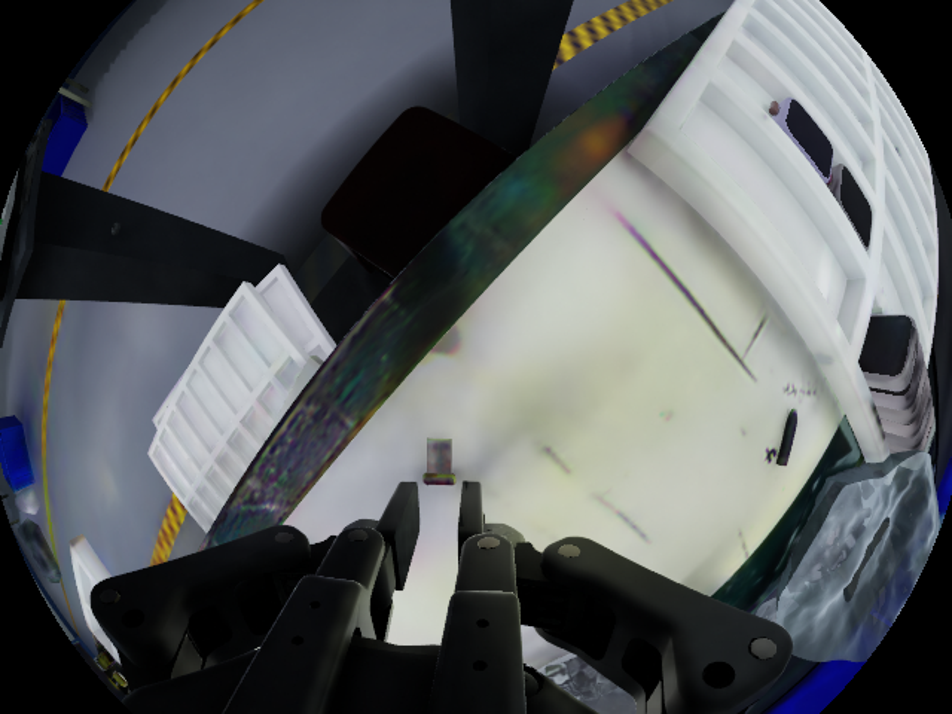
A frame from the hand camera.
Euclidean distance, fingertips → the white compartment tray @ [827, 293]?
237 mm
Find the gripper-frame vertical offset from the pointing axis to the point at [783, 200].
Up by 140 mm
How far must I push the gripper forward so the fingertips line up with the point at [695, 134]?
9 mm
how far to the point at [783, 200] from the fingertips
228 mm
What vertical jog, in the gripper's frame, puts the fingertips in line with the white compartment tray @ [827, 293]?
Up by 92 mm
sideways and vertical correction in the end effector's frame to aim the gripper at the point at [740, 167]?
Right by 147 mm, up by 151 mm
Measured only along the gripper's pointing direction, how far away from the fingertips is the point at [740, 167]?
9 mm
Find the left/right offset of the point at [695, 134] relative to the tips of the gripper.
Right by 120 mm
